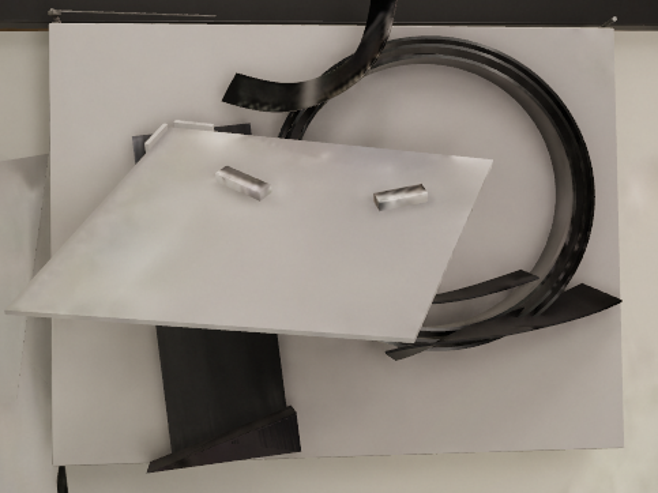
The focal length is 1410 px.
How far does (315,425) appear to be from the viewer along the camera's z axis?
1027 millimetres

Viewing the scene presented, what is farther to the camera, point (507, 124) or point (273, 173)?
point (507, 124)

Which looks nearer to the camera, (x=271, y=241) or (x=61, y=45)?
(x=271, y=241)

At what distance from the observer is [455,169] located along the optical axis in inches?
37.24

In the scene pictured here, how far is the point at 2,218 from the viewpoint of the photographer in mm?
1117

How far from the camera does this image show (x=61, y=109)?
101.8 centimetres

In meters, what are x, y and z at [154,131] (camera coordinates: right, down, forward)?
(-0.126, -0.083, 1.024)

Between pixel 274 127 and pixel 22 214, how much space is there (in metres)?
0.228

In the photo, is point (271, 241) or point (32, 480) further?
point (32, 480)

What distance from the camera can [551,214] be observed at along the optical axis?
3.447 ft

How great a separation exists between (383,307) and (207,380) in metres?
0.228

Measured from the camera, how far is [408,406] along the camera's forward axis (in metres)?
1.034

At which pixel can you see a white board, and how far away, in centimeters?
[383,224], 89.8 centimeters

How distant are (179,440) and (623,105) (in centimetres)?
46.6

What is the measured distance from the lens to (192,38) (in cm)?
103.0

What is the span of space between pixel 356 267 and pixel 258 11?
0.337m

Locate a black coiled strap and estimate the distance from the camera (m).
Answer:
[530, 90], 1.033 m

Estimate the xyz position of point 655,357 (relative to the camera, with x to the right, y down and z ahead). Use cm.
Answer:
(27.3, 9.3, 116.6)

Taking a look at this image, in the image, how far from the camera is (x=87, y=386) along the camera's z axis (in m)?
1.012
